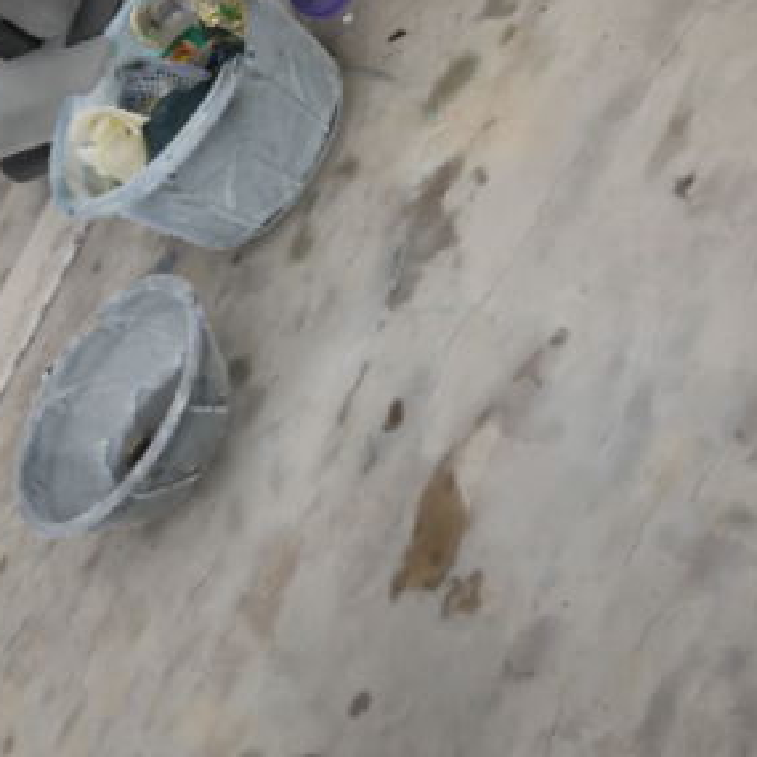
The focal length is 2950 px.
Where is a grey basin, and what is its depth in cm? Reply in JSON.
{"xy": [147, 439], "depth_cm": 464.4}
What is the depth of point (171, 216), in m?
4.619
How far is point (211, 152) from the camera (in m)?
4.518
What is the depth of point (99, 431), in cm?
470.3
